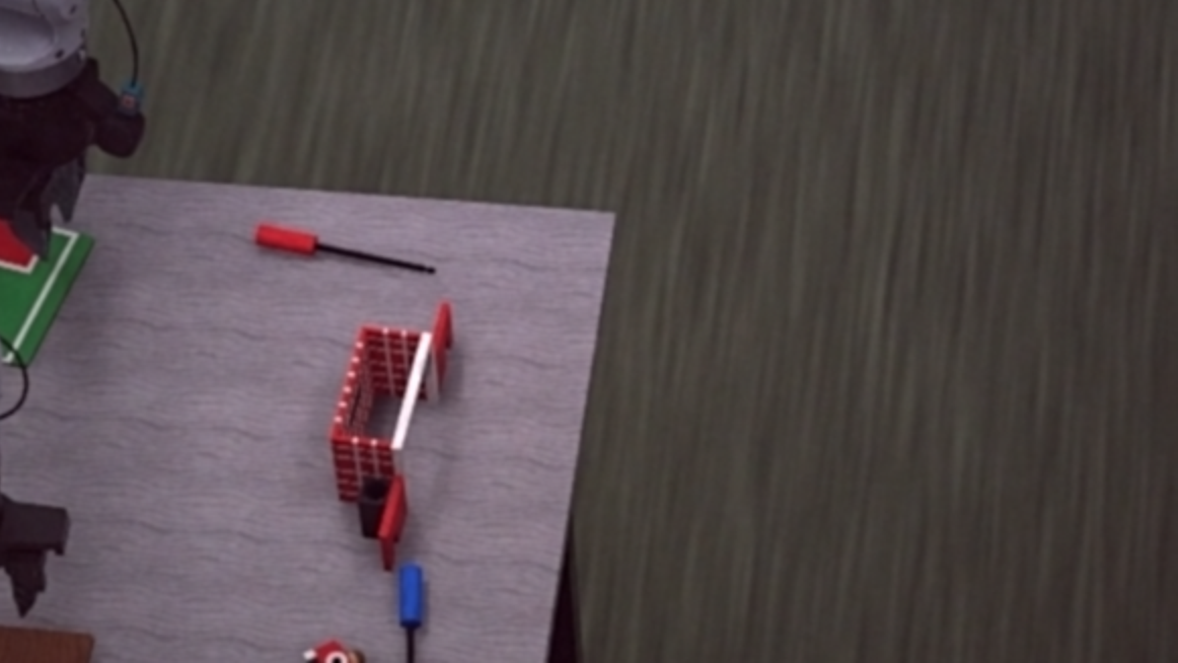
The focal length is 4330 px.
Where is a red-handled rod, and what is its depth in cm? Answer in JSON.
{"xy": [305, 248], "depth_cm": 289.1}
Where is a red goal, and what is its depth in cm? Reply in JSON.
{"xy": [372, 465], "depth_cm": 273.2}
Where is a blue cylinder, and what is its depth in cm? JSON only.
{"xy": [412, 623], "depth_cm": 269.7}
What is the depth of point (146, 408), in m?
2.83
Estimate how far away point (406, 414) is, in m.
2.73
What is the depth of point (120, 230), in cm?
292.4
